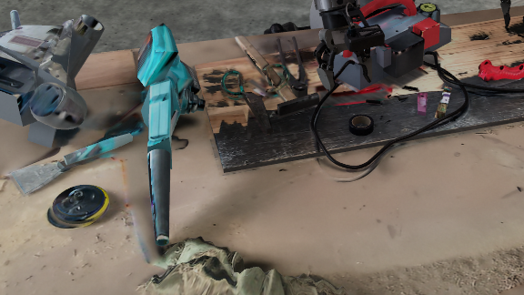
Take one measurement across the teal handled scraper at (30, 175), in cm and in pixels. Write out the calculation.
Real size ≈ 7.7 cm
Opposite edges: (18, 183), (53, 162)
Size in pixels = √((53 - 18)² + (183 - 162)²) = 41 px
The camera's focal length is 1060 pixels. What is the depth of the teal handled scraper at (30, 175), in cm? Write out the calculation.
Depth = focal length × real size / size in pixels = 1060 × 7.7 / 41 = 199.1 cm
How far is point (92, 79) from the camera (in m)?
2.205
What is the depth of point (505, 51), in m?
2.274
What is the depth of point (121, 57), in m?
2.271
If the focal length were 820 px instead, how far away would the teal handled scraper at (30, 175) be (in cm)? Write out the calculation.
Depth = focal length × real size / size in pixels = 820 × 7.7 / 41 = 154.0 cm
